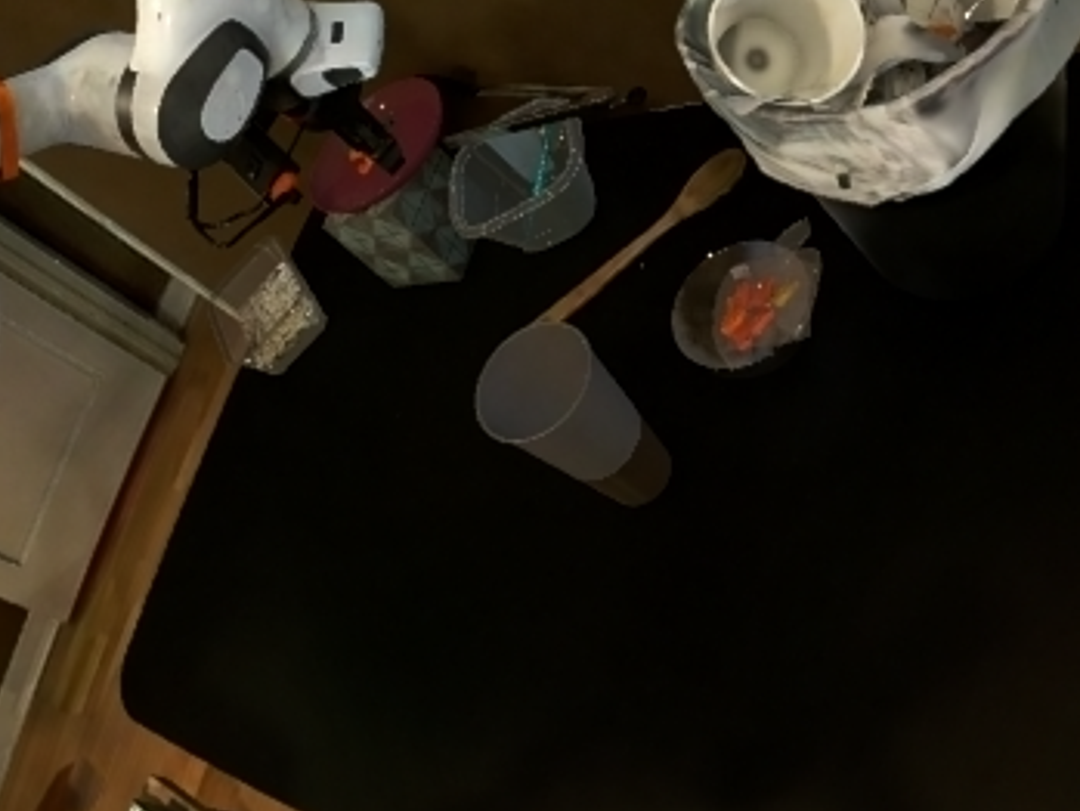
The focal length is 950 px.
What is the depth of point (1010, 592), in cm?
56.6
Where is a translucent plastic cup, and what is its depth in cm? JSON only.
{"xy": [552, 366], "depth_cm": 74.2}
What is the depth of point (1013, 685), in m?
0.53
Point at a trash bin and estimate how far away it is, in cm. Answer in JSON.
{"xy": [979, 202], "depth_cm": 56.9}
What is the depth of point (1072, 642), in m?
0.52
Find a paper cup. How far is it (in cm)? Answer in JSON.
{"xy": [799, 7], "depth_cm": 54.5}
